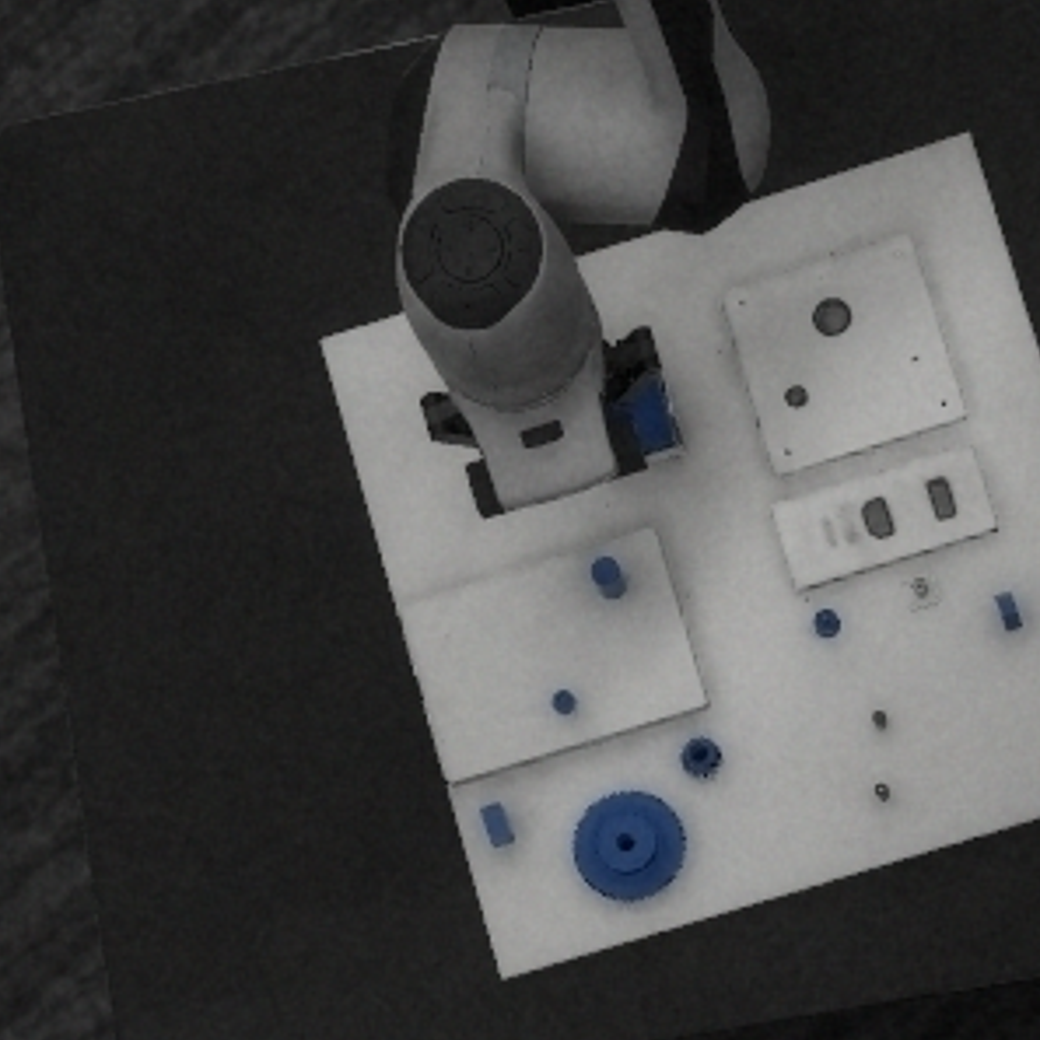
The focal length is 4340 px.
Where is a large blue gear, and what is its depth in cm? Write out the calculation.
Pixel: (607, 863)
Edge pixels: (588, 805), (668, 885)
Apparent size = sqrt((668 - 588)**2 + (885 - 805)**2) = 113 px
True size ~ 6.3 cm
Depth = focal length * true size / apparent size = 4340 * 6.3 / 113 = 242.0 cm
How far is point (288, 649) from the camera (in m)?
2.457
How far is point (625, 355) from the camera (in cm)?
231.6
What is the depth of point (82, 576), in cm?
248.4
